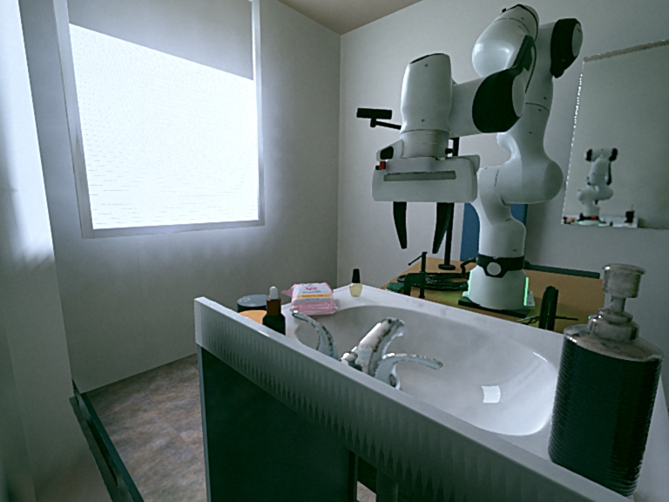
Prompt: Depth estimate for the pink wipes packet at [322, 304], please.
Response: 66.4 centimeters

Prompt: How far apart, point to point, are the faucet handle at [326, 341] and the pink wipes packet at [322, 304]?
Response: 22.5 centimeters

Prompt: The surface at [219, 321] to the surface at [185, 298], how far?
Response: 177.8 centimeters

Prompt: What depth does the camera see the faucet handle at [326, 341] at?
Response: 43.9 centimeters

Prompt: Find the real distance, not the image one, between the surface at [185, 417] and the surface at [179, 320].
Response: 69.5 centimeters

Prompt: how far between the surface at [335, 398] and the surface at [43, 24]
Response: 209.5 centimeters

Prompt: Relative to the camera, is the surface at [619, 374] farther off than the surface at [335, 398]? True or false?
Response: False

